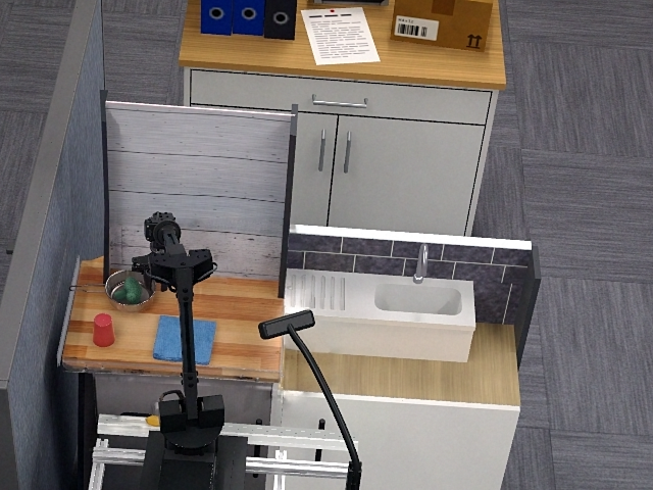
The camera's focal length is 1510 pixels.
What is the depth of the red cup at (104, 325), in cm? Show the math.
Real span ~ 6.2 cm
Edges: (104, 313), (104, 346)
Span in the image = 346 - 313 = 33 px
Distance from the camera = focal length * real span / span in the image = 1510 * 6.2 / 33 = 283.7 cm
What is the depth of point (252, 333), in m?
2.832
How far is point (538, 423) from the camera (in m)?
3.506
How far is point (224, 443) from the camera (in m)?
2.624
